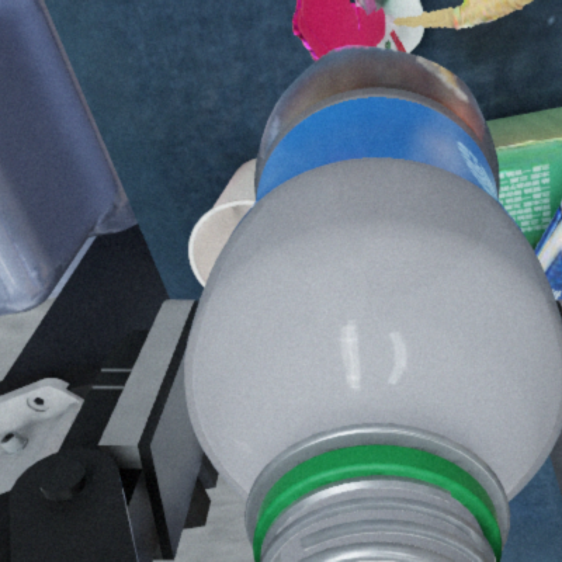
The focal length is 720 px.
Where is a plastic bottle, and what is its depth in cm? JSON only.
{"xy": [384, 429], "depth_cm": 8.1}
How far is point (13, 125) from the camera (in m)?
0.503
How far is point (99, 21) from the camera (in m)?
0.420
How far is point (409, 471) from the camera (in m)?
0.078
